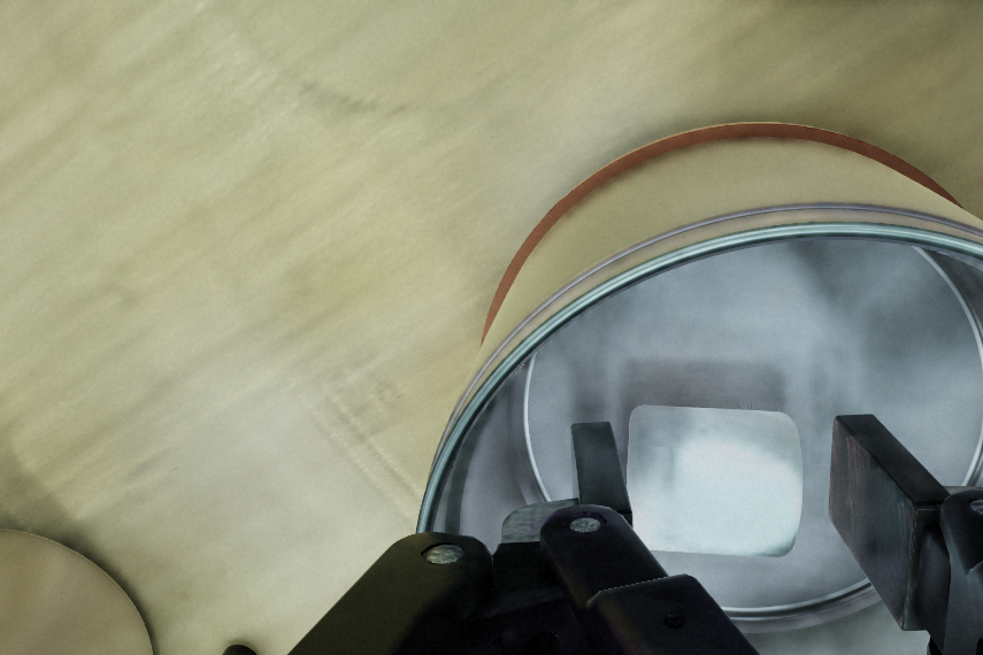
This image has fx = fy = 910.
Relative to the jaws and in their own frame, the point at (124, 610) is 14.1 centimeters to the left, 6.4 centimeters down and 5.7 centimeters forward.
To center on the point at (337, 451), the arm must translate left.
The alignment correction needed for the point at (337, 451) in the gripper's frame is 8.3 centimeters to the left and 2.0 centimeters down.
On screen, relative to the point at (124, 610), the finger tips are higher.
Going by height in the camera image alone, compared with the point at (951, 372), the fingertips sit lower.
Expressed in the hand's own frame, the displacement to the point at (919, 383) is 4.3 centimeters to the right, 0.9 centimeters up and 1.5 centimeters forward.
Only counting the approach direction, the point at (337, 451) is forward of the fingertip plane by 5.5 centimeters.
